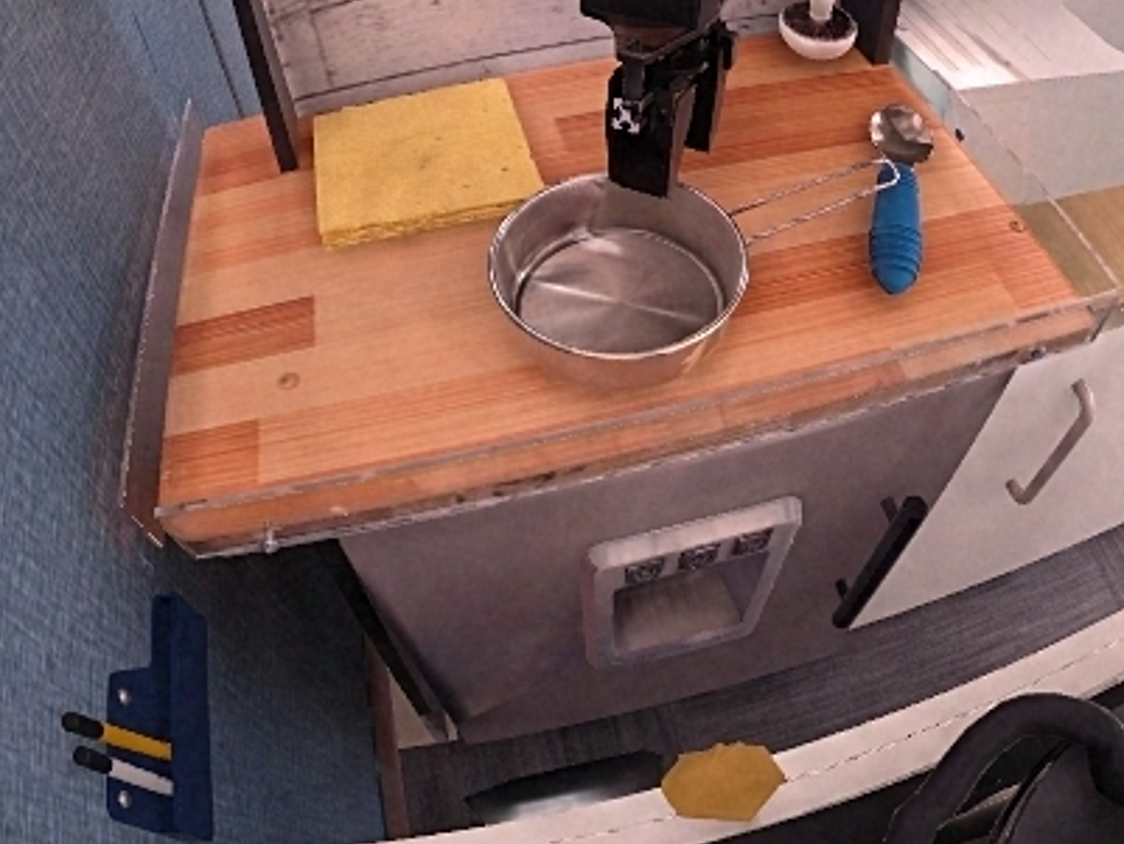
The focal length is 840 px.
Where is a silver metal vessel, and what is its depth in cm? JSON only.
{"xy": [648, 276], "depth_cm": 34.7}
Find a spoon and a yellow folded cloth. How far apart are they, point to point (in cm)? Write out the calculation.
Spoon: at (887, 231), depth ~ 33.2 cm
Yellow folded cloth: at (447, 175), depth ~ 39.3 cm
Difference in the image plane ~ 19.4 cm
Depth difference = 39.3 - 33.2 = 6.1 cm
Distance = sqrt(difference in the image plane**2 + depth difference**2) = sqrt(19.4**2 + 6.1**2) = 20.3 cm
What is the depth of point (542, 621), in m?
0.468
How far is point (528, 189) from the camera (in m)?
0.380
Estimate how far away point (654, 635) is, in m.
0.517
